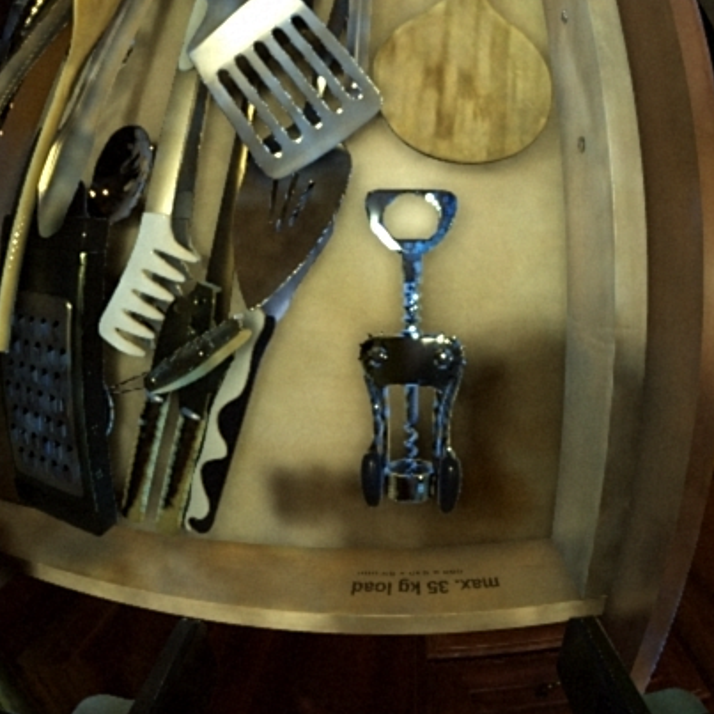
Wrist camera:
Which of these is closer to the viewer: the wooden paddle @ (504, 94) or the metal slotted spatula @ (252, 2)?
The metal slotted spatula

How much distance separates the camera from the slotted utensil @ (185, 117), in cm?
22.2 cm

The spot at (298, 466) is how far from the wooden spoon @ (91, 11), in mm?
329 mm

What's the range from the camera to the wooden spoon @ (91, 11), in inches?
8.3 in

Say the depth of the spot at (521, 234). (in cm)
24.6 cm

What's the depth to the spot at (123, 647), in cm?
36.3 cm

